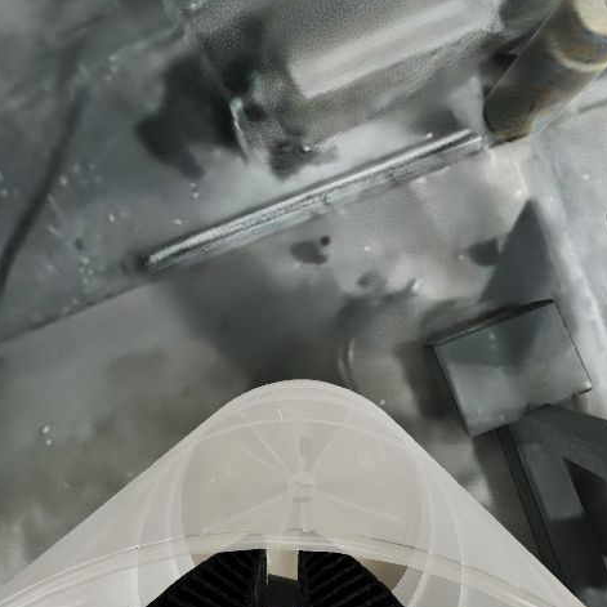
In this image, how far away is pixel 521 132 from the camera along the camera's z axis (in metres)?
0.205

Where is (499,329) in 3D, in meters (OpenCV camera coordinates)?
(0.099, 0.012, 0.188)

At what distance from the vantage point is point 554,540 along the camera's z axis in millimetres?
181

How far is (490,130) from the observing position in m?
0.215

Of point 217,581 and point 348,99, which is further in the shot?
point 348,99

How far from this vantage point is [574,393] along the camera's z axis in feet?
0.608

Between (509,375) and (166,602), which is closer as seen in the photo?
(166,602)

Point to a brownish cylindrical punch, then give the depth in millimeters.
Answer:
(568, 53), 158 millimeters

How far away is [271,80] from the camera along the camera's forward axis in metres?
0.194

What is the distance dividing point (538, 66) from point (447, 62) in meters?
0.052

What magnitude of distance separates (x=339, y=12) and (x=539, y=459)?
0.808ft

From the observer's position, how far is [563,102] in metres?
0.182

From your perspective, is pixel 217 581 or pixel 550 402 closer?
pixel 217 581

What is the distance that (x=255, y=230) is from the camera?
0.668ft

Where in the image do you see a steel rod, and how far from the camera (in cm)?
(330, 197), 20.3 cm

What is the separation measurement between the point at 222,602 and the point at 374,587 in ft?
0.116

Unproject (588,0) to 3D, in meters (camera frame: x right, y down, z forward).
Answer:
(0.116, -0.124, 0.149)

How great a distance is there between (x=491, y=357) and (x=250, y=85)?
18.8 centimetres

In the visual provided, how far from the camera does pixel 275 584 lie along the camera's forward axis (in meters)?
0.111
